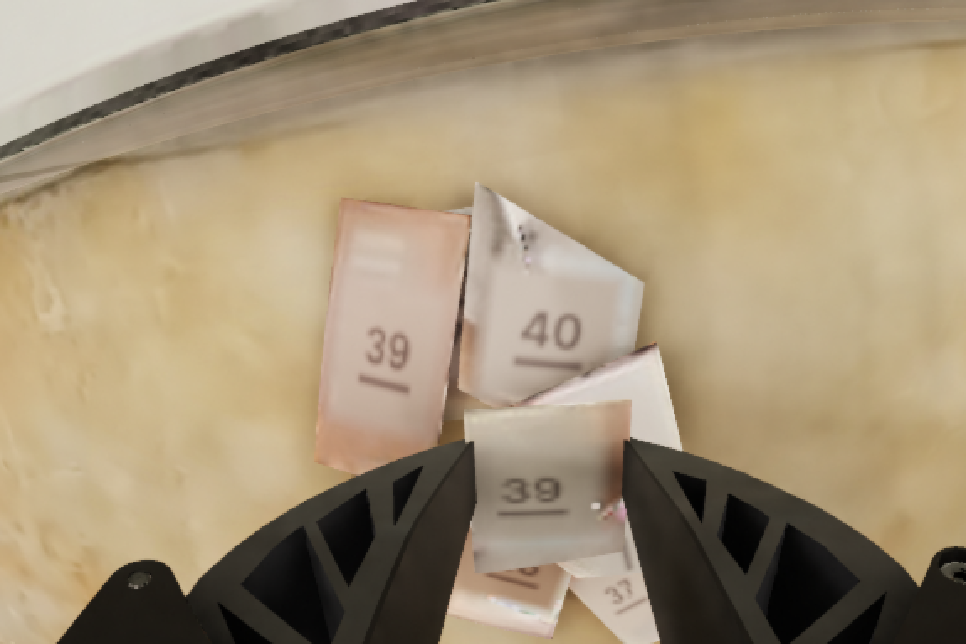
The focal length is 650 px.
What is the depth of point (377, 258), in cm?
14.4
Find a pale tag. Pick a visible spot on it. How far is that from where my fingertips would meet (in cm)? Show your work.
Where the fingertips would meet: pixel (548, 491), depth ≈ 11.5 cm
Pale tag: pixel (573, 458), depth ≈ 11.1 cm
Ahead = object depth - fingertip depth = 11.1 - 11.5 = -0.4 cm
Right of the fingertips ≈ 0.4 cm
Down from the fingertips ≈ -0.8 cm
Total distance = sqrt(ahead^2 + right^2 + down^2) = sqrt((-0.4)^2 + 0.4^2 + (-0.8)^2) = 1.0 cm
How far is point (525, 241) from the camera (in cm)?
14.2
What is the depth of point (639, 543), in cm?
9.8
